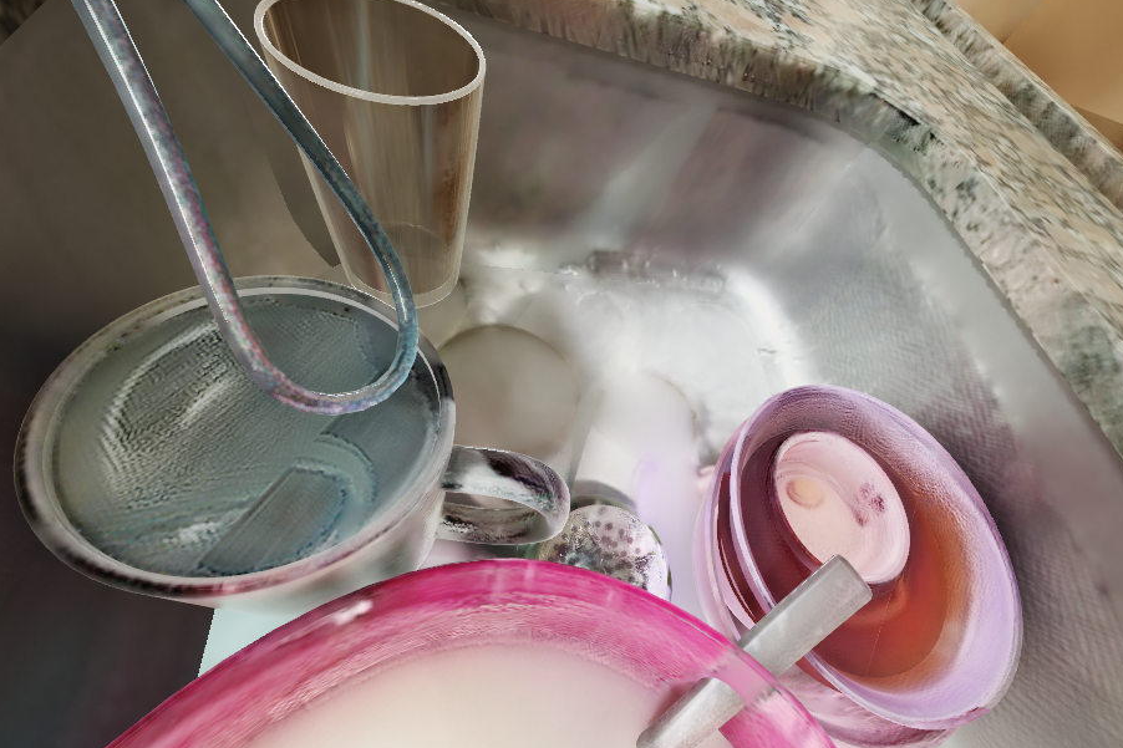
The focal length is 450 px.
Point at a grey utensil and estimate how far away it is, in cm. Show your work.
Location: (775, 642)
Endpoints: (756, 659), (857, 572)
Span in the image = √((857 - 756)² + (659 - 572)²) = 133 px
Real span ≈ 3.7 cm
Depth = focal length × real span / span in the image = 450 × 3.7 / 133 = 12.5 cm
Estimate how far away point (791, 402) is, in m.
0.185
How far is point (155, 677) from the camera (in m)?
0.136
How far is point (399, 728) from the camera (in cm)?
10.7
